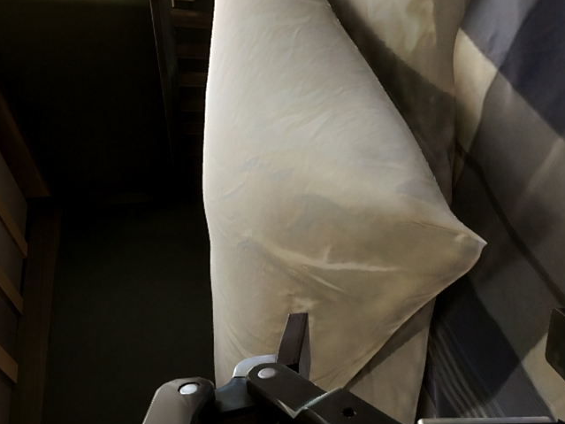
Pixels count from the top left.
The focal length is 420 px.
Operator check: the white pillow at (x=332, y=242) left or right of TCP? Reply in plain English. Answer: Left, no doubt.
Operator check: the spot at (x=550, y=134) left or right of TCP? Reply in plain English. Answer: Right, no doubt.
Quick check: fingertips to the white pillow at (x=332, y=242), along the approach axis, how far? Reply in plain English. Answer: Around 15 centimetres forward.
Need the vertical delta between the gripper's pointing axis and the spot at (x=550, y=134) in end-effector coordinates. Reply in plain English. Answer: Estimate: 7 centimetres up.
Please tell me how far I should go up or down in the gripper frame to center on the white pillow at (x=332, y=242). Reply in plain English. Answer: Move the gripper 1 centimetre down.
